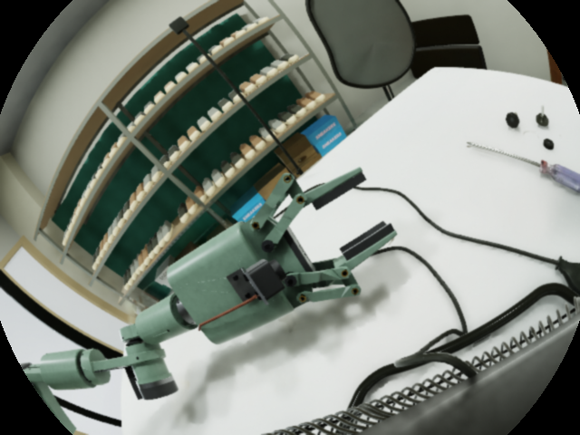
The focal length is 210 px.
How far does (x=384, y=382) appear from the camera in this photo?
138 millimetres

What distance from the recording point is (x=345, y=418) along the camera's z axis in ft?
0.271

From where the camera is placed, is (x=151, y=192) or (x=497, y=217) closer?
(x=497, y=217)

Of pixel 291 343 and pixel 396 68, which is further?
pixel 396 68

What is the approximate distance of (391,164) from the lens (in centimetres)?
31.2

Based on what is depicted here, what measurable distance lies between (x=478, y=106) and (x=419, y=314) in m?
0.403

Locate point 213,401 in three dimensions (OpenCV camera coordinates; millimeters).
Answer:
(-110, 265, 209)

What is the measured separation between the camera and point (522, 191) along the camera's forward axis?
142 millimetres

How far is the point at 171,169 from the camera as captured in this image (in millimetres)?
1399

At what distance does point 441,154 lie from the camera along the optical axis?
258mm

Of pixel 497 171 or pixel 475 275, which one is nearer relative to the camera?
pixel 475 275

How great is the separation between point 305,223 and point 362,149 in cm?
18.7

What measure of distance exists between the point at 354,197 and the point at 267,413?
0.323 metres

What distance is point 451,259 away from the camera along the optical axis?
0.172 m

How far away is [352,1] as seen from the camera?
2.073ft

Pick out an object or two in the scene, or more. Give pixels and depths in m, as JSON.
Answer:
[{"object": "black tube stand", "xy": [507, 315], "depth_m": 0.092}, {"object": "light stand", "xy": [179, 22], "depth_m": 0.645}]

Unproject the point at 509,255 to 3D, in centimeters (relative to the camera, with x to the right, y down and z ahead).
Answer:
(22.0, 3.8, 12.8)

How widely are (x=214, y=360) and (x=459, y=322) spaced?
32.6 cm
